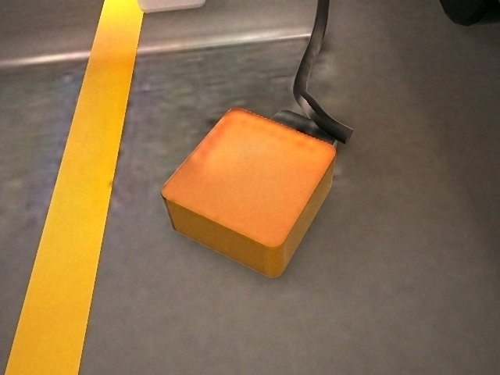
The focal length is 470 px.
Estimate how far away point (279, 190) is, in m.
0.290
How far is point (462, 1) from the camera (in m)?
0.420
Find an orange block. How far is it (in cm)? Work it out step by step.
Position in the image: (280, 192)
Edges: (196, 147), (315, 216)
Size in the image = √((315 - 196)² + (216 - 147)²) = 138 px
Actual size ≈ 9.2 cm
Depth = focal length × actual size / size in the image = 470 × 9.2 / 138 = 31.3 cm
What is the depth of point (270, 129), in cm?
32.0
